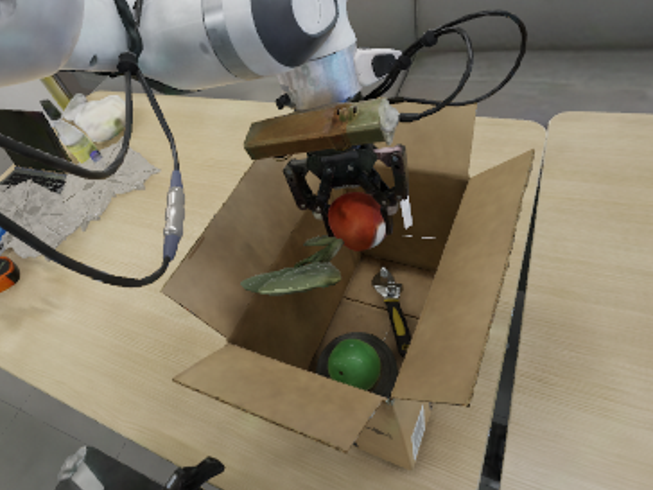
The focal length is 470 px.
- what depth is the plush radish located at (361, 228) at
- ~535mm
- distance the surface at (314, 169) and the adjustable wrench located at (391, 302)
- ~388mm
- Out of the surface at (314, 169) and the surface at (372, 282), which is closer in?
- The surface at (314, 169)
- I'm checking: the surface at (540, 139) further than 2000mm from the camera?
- No
